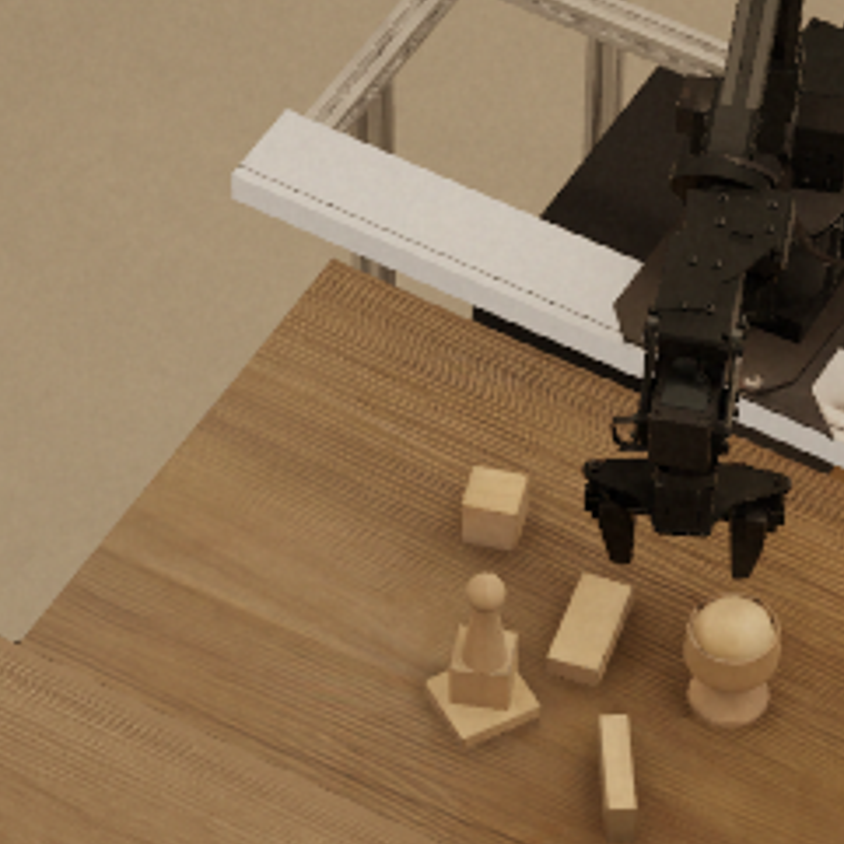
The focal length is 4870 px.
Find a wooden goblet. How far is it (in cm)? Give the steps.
Position in the image: (709, 695)
Opposite edges: (687, 660), (777, 660)
Size in the image = 777 - 687 = 90 px
Physical size ~ 4.6 cm
Depth = focal length * physical size / size in the image = 4870 * 4.6 / 90 = 248.9 cm
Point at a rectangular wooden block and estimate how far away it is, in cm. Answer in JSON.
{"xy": [611, 607], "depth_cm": 254.1}
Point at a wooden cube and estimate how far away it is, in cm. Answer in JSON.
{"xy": [502, 523], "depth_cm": 256.6}
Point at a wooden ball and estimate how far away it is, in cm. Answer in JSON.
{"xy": [723, 625], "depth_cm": 246.6}
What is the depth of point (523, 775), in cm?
248.8
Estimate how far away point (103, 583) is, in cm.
256.3
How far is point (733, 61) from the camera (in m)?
2.353
